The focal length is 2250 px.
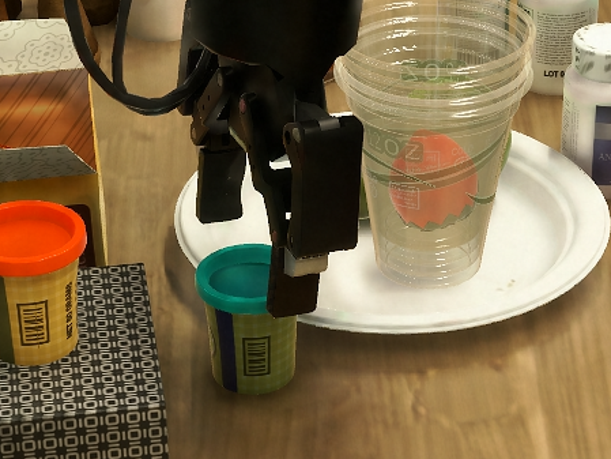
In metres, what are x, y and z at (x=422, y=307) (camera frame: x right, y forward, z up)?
(0.057, 1.094, -0.038)

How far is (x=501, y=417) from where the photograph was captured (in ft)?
3.336

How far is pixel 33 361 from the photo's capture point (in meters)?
0.947

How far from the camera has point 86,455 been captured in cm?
93.0

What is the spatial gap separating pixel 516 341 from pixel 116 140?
0.289 metres

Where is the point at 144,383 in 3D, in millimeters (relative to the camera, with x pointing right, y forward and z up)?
(-67, 937, -64)

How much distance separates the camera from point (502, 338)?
1.072 metres

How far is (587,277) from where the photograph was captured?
111.8 centimetres

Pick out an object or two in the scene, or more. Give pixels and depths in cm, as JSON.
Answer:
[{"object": "clear cup", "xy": [442, 175], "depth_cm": 105.9}, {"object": "white bottle", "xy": [592, 130], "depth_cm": 116.4}, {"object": "orange-lidded tub", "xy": [29, 303], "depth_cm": 93.0}]

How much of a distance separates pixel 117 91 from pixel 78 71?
225mm

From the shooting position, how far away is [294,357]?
104.1 centimetres

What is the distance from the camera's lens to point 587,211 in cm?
113.2

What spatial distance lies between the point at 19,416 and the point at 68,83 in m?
0.273

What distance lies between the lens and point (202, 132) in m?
1.020

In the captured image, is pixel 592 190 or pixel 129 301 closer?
pixel 129 301

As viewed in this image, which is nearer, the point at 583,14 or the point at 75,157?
the point at 75,157

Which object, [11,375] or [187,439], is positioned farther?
[187,439]
